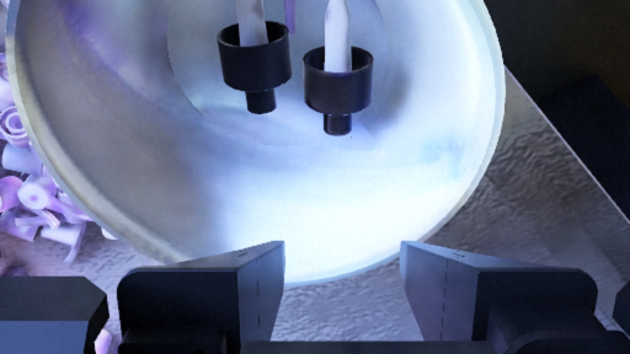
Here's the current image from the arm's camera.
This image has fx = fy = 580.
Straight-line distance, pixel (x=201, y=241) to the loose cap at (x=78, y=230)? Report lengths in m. 0.096 m
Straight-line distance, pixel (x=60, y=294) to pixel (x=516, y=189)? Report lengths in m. 0.248 m
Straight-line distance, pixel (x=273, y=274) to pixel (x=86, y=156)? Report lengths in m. 0.099 m
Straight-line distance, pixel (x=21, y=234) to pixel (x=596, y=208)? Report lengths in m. 0.311 m
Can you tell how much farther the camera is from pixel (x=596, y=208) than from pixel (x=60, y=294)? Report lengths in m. 0.194 m
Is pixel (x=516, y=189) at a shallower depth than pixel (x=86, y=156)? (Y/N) N
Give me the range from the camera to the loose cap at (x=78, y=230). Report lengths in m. 0.311 m
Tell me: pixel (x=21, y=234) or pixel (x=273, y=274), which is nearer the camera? pixel (x=273, y=274)
